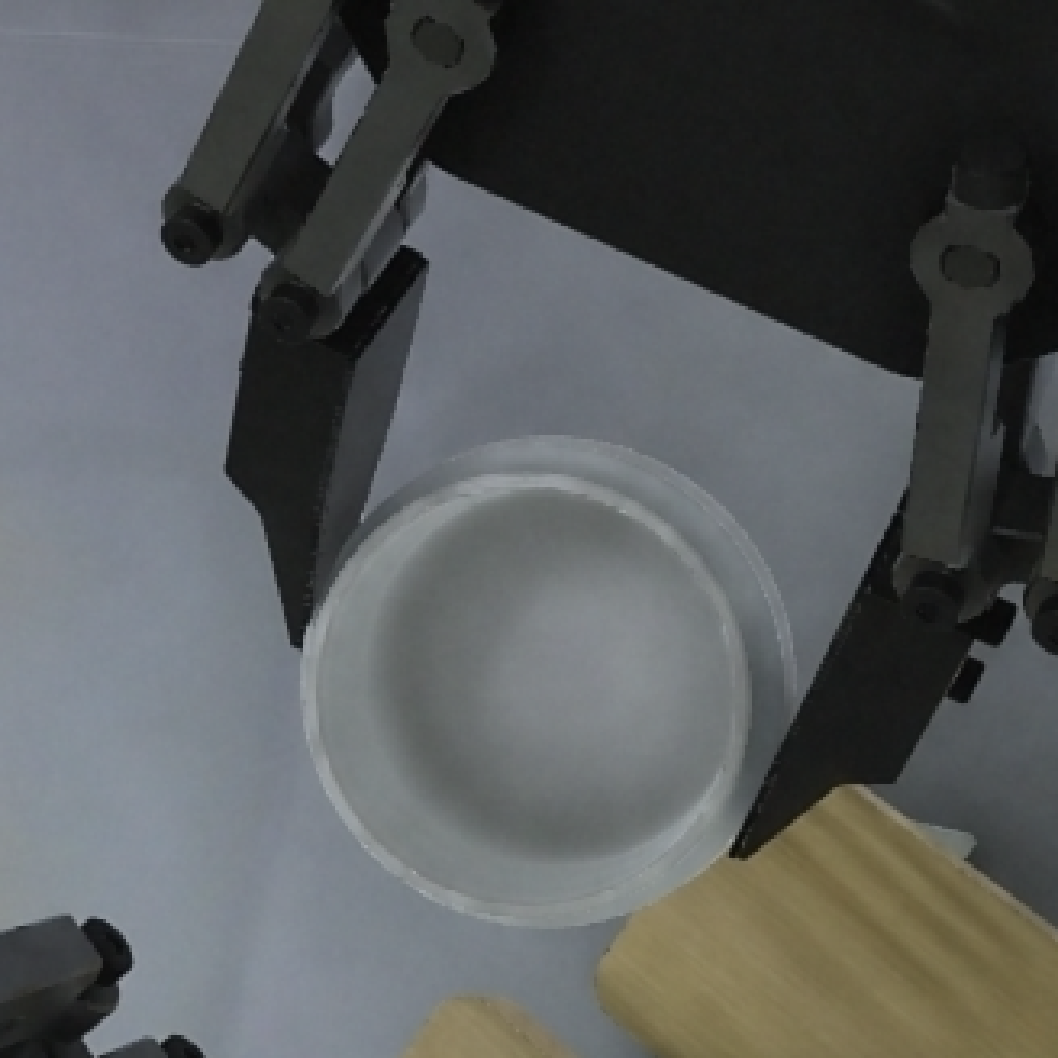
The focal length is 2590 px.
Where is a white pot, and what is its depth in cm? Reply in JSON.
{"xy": [466, 711], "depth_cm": 35.1}
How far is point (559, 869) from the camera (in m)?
0.331
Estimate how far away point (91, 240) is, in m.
0.564
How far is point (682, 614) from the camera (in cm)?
34.1
